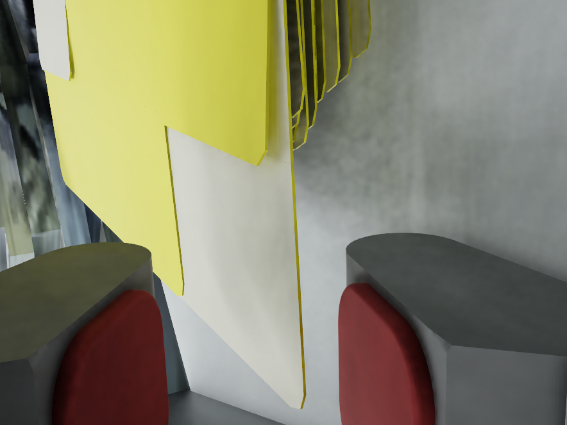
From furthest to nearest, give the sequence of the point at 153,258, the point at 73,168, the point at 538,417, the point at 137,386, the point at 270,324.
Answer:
the point at 73,168 → the point at 153,258 → the point at 270,324 → the point at 137,386 → the point at 538,417

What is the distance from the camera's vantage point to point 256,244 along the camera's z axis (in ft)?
0.403

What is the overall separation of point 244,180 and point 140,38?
0.052m

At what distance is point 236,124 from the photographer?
114 mm

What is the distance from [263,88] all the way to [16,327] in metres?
0.047

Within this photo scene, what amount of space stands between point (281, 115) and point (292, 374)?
0.146 feet

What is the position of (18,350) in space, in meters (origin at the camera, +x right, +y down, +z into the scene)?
(-0.030, 0.016, 0.081)

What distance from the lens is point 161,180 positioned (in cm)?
16.1

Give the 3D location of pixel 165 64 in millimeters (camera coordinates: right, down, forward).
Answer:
(-23, -29, 138)

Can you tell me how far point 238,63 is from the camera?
0.110 m

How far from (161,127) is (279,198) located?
51mm

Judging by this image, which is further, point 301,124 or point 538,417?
point 301,124

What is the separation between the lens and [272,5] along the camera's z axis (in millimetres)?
101

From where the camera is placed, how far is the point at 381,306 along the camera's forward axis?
0.311ft

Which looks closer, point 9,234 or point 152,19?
point 152,19

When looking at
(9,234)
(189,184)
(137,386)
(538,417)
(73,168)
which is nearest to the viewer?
(538,417)

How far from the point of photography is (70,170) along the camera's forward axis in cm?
25.5

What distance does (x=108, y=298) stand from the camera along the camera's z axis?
99 millimetres

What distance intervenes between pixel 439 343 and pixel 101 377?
43 millimetres

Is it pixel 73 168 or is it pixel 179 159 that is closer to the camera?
pixel 179 159

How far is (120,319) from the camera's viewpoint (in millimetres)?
97

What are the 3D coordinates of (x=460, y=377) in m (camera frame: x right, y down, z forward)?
(0.020, 0.018, 0.080)

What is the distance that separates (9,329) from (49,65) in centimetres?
17.2
